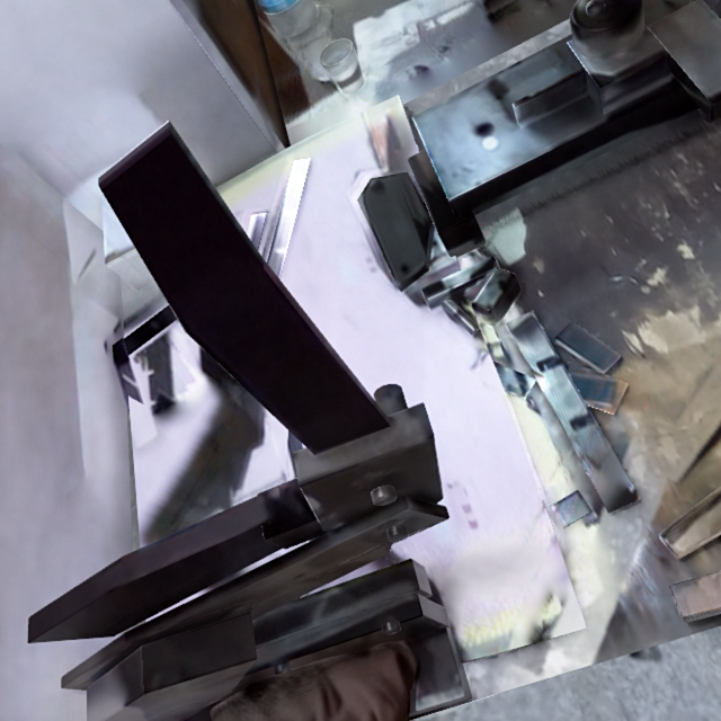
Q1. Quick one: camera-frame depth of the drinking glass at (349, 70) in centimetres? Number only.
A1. 92.4

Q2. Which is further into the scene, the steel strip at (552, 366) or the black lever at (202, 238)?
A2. steel strip

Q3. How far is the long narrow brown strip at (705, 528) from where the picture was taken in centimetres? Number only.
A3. 46.7

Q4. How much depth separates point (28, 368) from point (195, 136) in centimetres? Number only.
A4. 14.9

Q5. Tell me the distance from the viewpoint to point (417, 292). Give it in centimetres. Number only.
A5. 65.9

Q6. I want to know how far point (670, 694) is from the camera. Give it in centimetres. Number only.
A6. 43.1

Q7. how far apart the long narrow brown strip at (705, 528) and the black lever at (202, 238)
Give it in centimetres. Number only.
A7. 40.8

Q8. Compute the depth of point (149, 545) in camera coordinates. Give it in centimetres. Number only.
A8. 44.3

